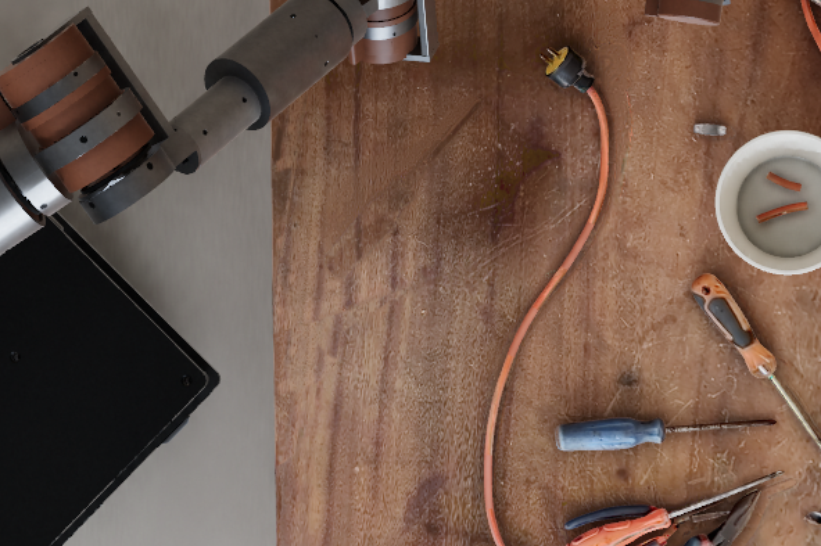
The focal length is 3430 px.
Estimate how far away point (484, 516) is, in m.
3.36
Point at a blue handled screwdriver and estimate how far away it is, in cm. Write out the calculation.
Pixel: (578, 433)
Edge pixels: (554, 436), (775, 423)
Span in the image = sqrt((775 - 554)^2 + (436 - 423)^2) = 221 px
Real span ≈ 21.4 cm
Depth = focal length * real span / span in the image = 3430 * 21.4 / 221 = 332.1 cm
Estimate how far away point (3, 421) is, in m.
3.83
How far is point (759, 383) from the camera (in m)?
3.34
